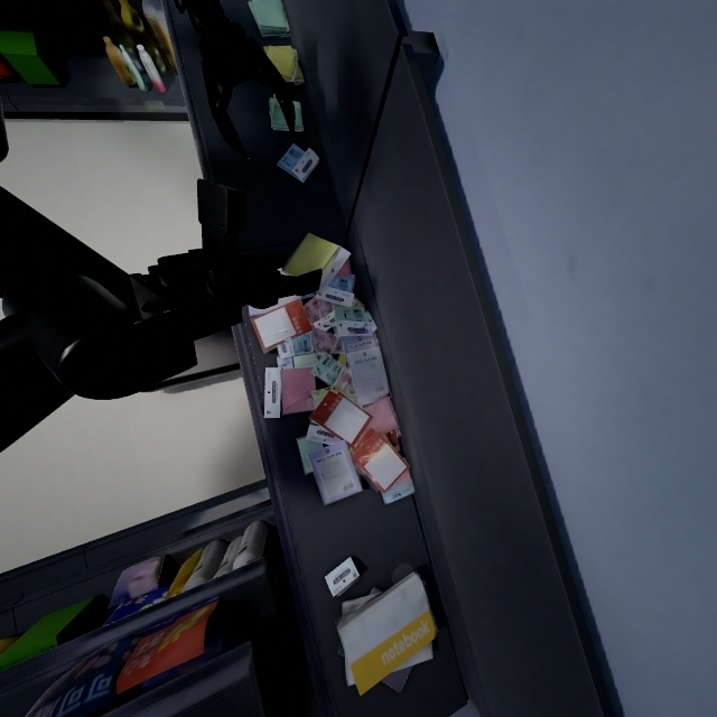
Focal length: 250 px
Compared to the point at (136, 318), how much farther from the lens is the pink note pack @ (382, 415)? Roughly is fine. Reply in plain English. How much farther the pink note pack @ (382, 415) is than the point at (136, 318) from the camera: 39 cm.
How much is the distance from the point at (388, 396) to the point at (136, 318)? Roughly is fine. Reply in plain English. A straight line from the point at (388, 396) to the point at (136, 318) would be 50 cm long.
Based on this photo, what's the distance between the pink note pack @ (382, 415) and the red white note pack @ (353, 418)? Roughly is fine. Reply in plain English. The distance separating the pink note pack @ (382, 415) and the red white note pack @ (353, 418) is roughly 8 cm.
Judging by depth only, is the point at (3, 126) nearer to the viewer than the point at (372, 640)? yes
distance the point at (334, 281) and the point at (3, 126)
Roughly is fine. Reply in plain English. The actual distance between the point at (334, 281) and the point at (3, 126) is close to 52 cm.
30 cm — is the red white note pack @ (353, 418) closer than that to the camera? no
